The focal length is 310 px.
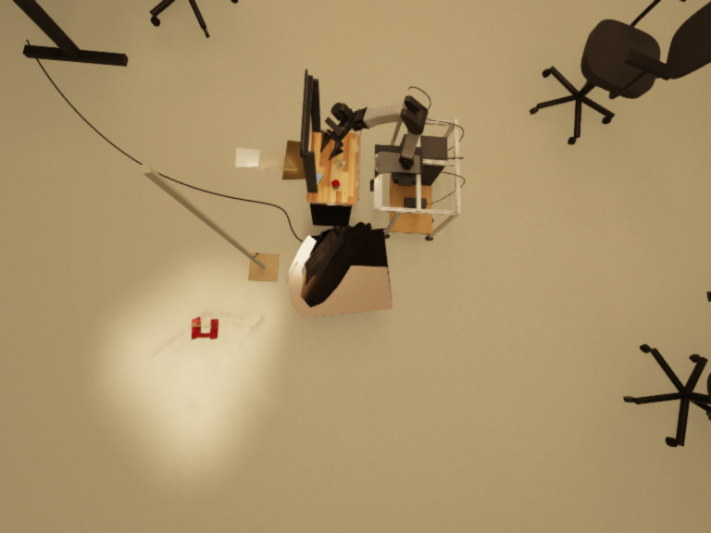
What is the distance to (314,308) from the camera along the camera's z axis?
1503mm

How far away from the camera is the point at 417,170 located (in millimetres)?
1593

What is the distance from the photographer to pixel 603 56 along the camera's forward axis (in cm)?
193.3

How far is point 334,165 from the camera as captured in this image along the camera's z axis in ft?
5.224

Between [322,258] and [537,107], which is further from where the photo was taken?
[537,107]

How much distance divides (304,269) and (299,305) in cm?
17.7

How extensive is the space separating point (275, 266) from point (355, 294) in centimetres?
70.9

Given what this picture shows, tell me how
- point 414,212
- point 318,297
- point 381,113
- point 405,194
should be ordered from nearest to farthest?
point 381,113 → point 318,297 → point 414,212 → point 405,194

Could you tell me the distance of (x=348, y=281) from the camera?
1.539 metres

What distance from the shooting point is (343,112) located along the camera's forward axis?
4.317 ft

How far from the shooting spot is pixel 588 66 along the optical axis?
191.6 centimetres

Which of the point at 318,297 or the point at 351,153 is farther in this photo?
the point at 351,153

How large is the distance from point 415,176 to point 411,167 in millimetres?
58

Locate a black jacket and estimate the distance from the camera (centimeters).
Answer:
(318, 272), 150.7 centimeters

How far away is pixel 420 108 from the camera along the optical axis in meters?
1.231

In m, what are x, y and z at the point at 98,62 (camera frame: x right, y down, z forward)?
(-1.781, -1.415, 2.146)

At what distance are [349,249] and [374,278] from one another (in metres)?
0.191

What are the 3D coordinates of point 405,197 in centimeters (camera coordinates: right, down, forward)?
(31.8, -43.4, 194.9)
